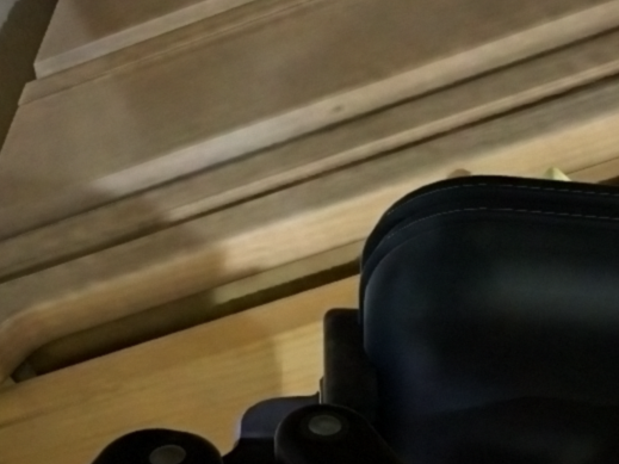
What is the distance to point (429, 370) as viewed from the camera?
138 mm

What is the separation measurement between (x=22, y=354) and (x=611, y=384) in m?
0.278

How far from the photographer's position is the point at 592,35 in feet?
1.217

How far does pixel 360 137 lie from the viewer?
36.4 cm

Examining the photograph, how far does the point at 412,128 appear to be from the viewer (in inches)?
14.04

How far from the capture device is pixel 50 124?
0.472 meters

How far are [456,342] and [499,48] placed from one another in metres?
0.266

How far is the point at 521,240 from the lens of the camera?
0.434 ft

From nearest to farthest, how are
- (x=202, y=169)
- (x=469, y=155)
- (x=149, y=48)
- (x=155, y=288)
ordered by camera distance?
(x=469, y=155) → (x=155, y=288) → (x=202, y=169) → (x=149, y=48)

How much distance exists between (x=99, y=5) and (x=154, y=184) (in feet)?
0.667

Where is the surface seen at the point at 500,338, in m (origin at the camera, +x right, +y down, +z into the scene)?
(0.026, 0.014, 0.132)

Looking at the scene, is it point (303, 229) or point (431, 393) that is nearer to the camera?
point (431, 393)

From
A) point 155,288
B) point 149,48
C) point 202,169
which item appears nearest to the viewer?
point 155,288

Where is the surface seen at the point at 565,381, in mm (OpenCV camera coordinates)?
(36, 21, 136)

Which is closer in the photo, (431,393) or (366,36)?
(431,393)

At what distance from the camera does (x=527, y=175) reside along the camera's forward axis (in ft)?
1.095

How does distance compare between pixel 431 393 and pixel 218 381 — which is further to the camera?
pixel 218 381

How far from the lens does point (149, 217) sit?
37.7 centimetres

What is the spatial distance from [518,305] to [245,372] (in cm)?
21.9

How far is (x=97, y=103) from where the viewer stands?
1.545 feet

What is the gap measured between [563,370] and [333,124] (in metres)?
0.265

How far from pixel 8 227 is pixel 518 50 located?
0.222 metres

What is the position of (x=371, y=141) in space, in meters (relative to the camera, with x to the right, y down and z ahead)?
(0.023, -0.033, 0.360)
